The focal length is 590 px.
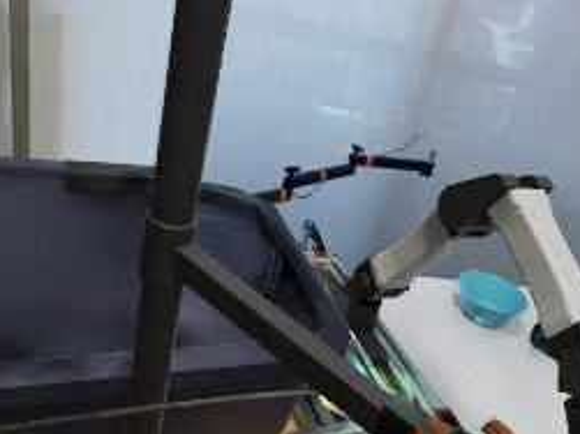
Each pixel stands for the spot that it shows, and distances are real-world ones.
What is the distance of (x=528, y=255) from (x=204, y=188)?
21.19 inches

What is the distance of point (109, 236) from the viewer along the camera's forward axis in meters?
0.835

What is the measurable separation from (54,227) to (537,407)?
3.014ft

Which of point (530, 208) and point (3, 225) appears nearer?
point (530, 208)

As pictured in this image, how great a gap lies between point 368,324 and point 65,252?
20.19 inches

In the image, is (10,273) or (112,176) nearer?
(10,273)

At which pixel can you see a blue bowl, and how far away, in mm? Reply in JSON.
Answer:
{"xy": [504, 301], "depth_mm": 1394}

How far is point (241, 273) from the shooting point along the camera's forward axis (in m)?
0.823

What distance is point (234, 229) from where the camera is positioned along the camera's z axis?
0.930 m

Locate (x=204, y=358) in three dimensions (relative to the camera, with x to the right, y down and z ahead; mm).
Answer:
(-89, 153, 631)

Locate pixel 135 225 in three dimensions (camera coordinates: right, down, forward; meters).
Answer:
(-0.218, 0.015, 0.877)

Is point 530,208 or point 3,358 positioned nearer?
point 3,358

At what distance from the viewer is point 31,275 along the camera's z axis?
721 millimetres

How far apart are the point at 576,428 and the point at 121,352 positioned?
0.506m

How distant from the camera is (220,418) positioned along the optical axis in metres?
0.719

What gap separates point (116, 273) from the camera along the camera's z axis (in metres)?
0.761

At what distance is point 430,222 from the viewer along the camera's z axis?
840mm

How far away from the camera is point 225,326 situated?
0.711m
